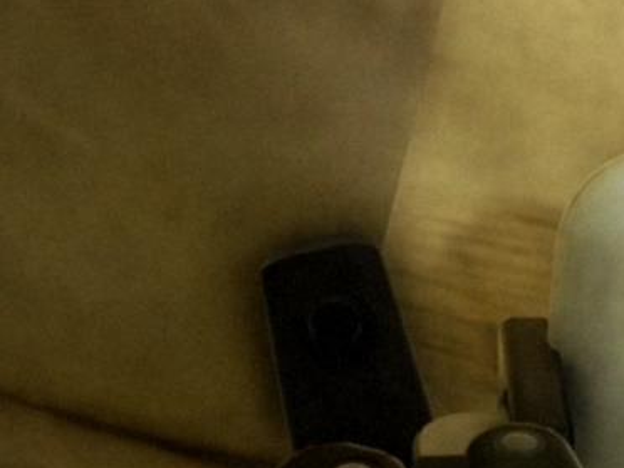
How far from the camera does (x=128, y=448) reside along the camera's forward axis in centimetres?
21.5

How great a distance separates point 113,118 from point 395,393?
0.07 m

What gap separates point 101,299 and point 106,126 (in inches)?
1.22

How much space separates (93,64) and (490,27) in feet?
0.22

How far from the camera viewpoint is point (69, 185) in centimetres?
20.2

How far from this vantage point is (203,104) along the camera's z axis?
7.67 inches

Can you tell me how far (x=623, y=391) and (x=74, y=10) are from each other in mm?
109

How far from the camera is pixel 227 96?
0.636 ft

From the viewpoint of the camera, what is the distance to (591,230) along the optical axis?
0.14m

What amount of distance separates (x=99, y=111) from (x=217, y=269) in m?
0.03

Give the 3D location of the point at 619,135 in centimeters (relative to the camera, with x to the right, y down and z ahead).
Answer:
(5.4, -1.7, 19.1)

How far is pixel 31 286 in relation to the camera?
0.678ft

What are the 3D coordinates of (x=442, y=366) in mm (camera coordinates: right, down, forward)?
(24, 25, 207)

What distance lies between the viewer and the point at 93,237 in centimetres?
20.4

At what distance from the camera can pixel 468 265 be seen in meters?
0.20

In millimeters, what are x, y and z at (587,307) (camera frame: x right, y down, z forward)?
(36, 10, 145)

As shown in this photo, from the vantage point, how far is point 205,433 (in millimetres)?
211
